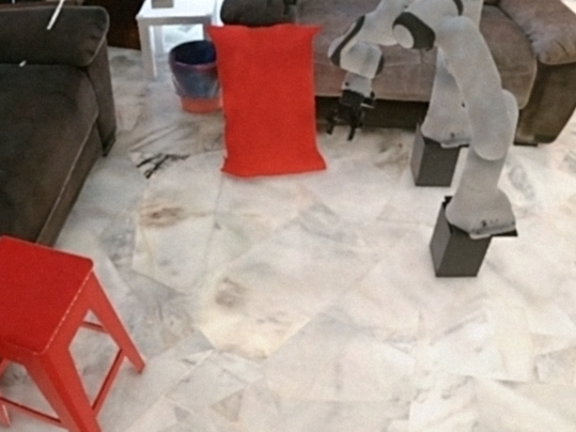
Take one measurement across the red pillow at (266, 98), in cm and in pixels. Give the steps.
True size ~ 53.4 cm
Endpoints: (264, 28), (269, 176)
Size in the image = sqrt((269 - 264)**2 + (176 - 28)**2) = 148 px
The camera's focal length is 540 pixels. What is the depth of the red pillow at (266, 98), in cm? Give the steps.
Depth = focal length * true size / size in the image = 540 * 53.4 / 148 = 194.8 cm
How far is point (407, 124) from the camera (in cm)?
210.1
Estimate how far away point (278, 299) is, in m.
1.533
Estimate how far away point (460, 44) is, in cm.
120.1
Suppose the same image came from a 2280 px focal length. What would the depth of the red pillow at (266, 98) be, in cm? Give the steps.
Depth = focal length * true size / size in the image = 2280 * 53.4 / 148 = 822.6 cm
